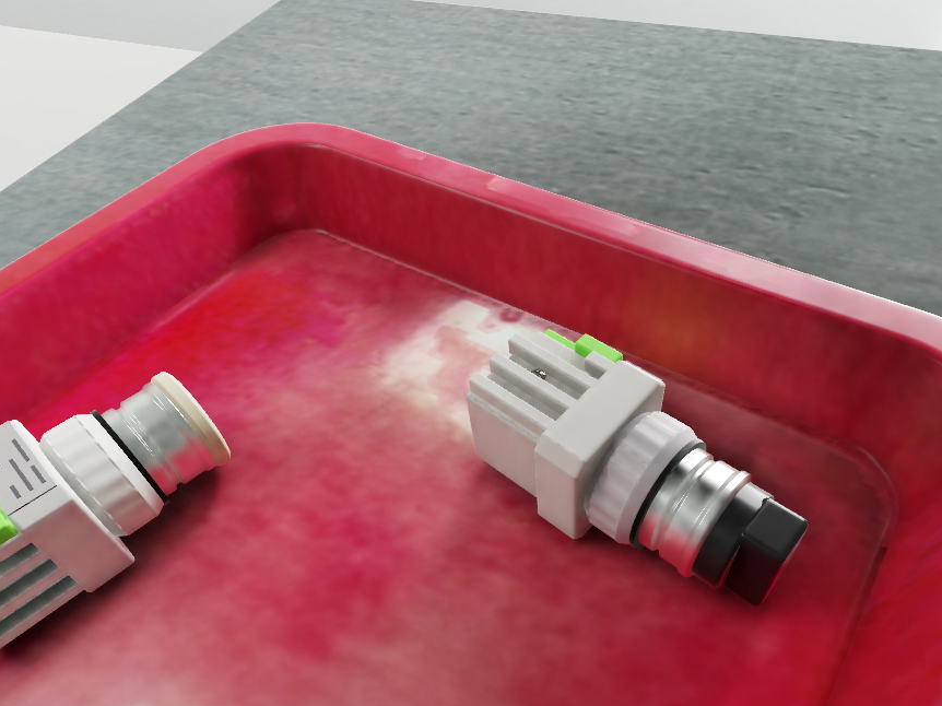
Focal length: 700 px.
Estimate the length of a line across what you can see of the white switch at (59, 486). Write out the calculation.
Real size ≈ 3.9 cm
Endpoints: (18, 420), (115, 575)
Size in the image = √((115 − 18)² + (575 − 420)²) = 183 px
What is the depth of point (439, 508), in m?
0.165
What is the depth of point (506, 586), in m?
0.151
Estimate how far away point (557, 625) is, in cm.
14.5
